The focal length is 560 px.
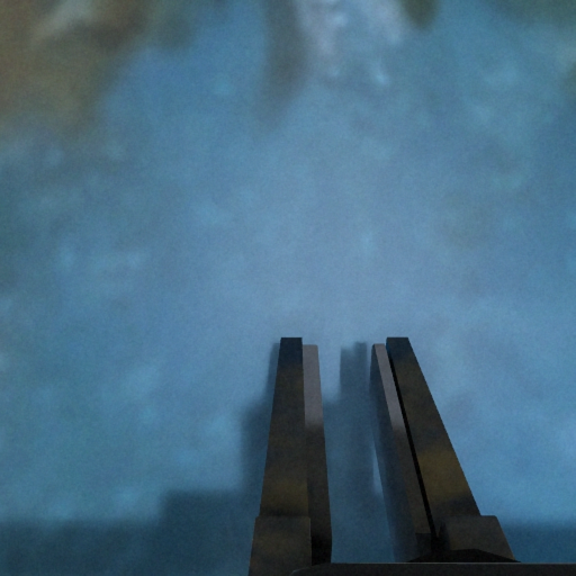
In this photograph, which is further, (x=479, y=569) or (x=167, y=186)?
(x=167, y=186)

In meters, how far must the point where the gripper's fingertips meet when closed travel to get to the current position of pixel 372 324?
0.04

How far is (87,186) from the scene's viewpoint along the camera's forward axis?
0.500ft

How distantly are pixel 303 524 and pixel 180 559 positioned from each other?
0.09m

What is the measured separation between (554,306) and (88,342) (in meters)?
0.12

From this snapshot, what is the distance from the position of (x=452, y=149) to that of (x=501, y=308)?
45 millimetres

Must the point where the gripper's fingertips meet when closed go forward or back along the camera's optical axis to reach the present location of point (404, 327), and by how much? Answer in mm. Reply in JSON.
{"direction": "forward", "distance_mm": 37}

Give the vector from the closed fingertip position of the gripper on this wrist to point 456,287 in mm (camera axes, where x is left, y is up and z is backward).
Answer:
(-34, 17, -38)

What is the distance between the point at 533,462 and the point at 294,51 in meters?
0.13

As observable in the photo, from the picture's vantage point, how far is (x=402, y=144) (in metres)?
0.15

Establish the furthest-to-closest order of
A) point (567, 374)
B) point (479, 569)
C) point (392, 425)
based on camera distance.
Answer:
point (567, 374)
point (392, 425)
point (479, 569)

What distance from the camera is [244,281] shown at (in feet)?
0.49

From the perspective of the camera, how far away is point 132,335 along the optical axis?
0.15m

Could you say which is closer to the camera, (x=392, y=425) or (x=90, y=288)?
(x=392, y=425)

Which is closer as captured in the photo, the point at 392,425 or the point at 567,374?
the point at 392,425

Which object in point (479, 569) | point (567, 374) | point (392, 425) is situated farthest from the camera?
point (567, 374)

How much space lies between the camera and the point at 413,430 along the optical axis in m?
0.09

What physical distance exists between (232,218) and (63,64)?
0.06 m

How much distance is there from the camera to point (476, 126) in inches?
5.96

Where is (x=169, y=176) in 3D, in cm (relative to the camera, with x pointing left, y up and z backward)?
(3.2, 3.0, -15.2)

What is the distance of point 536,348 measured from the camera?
0.484ft

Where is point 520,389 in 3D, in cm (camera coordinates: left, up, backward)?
(-6.1, -2.7, -14.7)

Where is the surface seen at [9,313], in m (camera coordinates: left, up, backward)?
(0.075, -0.007, -0.151)

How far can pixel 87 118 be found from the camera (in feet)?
0.50

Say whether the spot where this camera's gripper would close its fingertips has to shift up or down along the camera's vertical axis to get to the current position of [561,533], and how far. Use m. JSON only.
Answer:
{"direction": "down", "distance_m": 0.047}

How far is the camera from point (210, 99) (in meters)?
0.15

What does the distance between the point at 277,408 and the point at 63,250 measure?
0.09m
